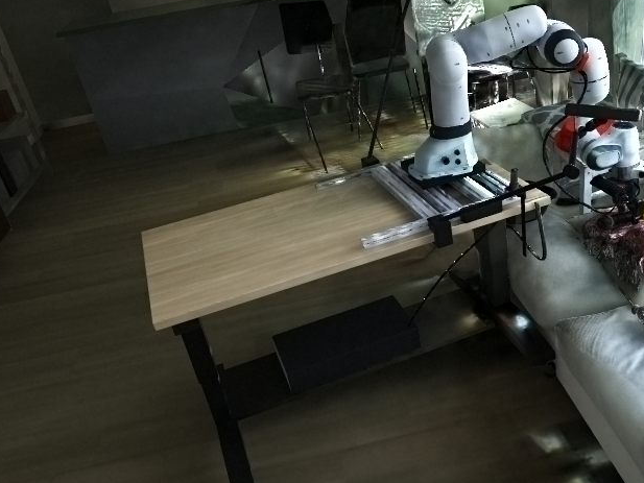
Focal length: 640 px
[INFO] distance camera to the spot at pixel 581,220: 2.2 m
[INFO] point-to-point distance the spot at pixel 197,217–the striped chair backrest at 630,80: 1.6 m
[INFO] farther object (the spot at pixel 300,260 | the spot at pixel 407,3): The spot at pixel 407,3
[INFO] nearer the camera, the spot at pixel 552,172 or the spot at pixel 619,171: The spot at pixel 619,171
